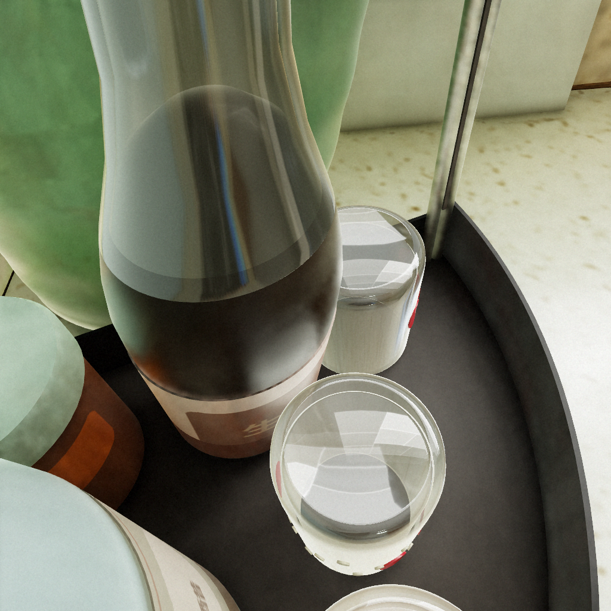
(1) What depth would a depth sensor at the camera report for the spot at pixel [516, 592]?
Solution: about 6.6 inches
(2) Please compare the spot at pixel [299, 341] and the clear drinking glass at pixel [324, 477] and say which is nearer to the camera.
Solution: the spot at pixel [299, 341]
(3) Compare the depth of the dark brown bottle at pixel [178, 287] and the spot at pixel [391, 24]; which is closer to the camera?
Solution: the dark brown bottle at pixel [178, 287]
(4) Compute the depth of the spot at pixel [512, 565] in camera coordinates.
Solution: about 6.8 inches
